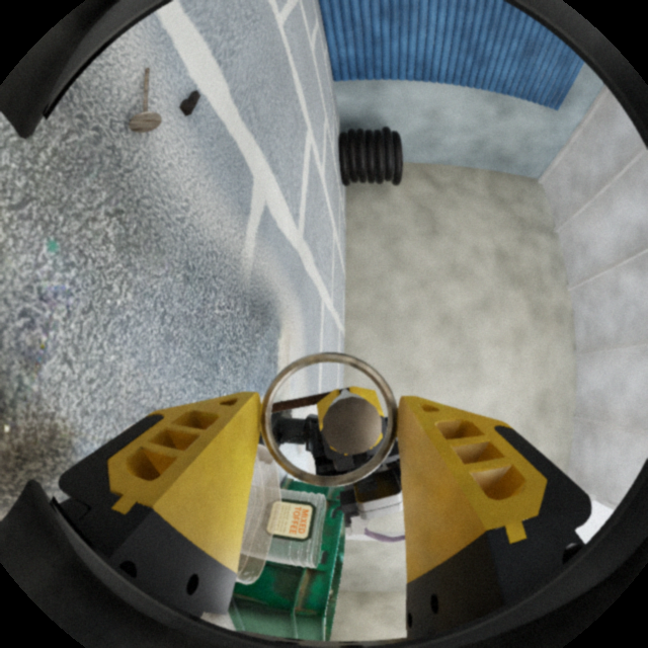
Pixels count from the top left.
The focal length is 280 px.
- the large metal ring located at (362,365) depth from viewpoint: 9.5 centimetres
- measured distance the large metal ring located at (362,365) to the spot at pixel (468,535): 6.6 centimetres
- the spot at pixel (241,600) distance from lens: 29.2 centimetres
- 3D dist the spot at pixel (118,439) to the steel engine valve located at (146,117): 28.1 centimetres
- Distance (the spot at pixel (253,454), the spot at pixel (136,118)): 29.3 centimetres
